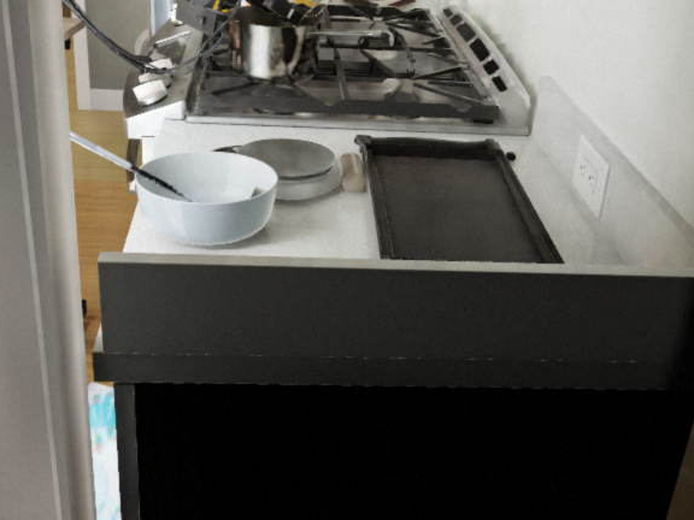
Input: So how far away from us is the range knob near (x=156, y=95) in this picture (feet)? A rough figure will do.
Output: Approx. 5 ft
Input: Which one is more in the foreground, the spot at pixel (x=545, y=63) or the spot at pixel (x=393, y=490)?
Output: The spot at pixel (x=393, y=490)
Input: Please tell me the depth of the utensil near (x=176, y=190) as seen from the camera. Give it in feet. A rough figure will do.
Output: Approx. 4 ft
Input: Estimate how far the spot at pixel (x=545, y=63) lies from the range knob near (x=156, y=95) in the physical scene. Give it in feet. A rough figure will do.
Output: Approx. 2 ft
Input: Give me the range from the camera to the spot at pixel (x=225, y=4). Give it in feet. A rough figure will do.
Output: Approx. 7 ft
Input: Estimate the camera's range to the spot at pixel (x=510, y=43). Give it in feet. A rough figure will do.
Output: Approx. 6 ft
Input: Which one is farther, camera-wise: the spot at pixel (x=428, y=232) or the spot at pixel (x=104, y=37)?
Output: The spot at pixel (x=104, y=37)
Input: What's the distance between the utensil near (x=176, y=190) and the spot at pixel (x=428, y=232) (feet)? A rough figure will do.
Output: Approx. 1 ft
